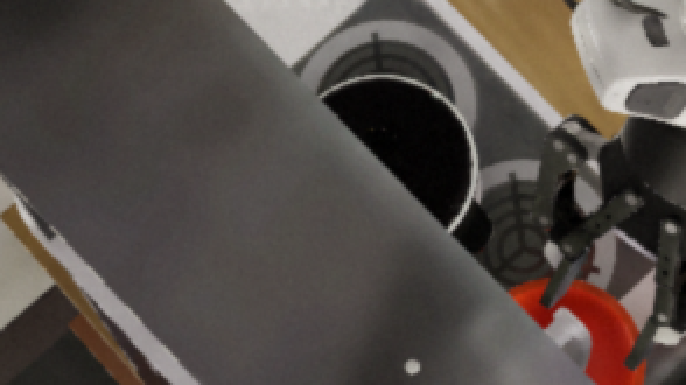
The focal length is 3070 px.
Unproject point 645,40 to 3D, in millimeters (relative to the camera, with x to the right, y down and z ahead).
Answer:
(146, -74, 1483)

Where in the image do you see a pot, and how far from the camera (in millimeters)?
[474, 232], 1895 millimeters

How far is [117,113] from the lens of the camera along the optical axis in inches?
63.17

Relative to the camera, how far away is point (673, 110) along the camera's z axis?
148.1cm

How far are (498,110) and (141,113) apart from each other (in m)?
0.42

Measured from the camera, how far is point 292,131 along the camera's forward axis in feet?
5.23

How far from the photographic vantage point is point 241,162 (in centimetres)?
159.1

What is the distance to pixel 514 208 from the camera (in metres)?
1.95

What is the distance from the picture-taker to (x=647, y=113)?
1.48 meters

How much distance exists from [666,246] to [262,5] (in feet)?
1.67

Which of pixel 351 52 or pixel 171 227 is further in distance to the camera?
pixel 351 52

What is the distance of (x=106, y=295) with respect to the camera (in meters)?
1.96

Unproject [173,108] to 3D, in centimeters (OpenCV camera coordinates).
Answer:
(-8.8, -4.4, 160.3)

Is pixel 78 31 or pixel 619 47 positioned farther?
pixel 78 31

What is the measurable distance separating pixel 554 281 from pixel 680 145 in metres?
0.14

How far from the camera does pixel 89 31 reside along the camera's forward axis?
1618mm

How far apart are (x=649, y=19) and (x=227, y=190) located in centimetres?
24.5

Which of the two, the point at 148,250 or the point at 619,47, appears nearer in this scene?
the point at 619,47
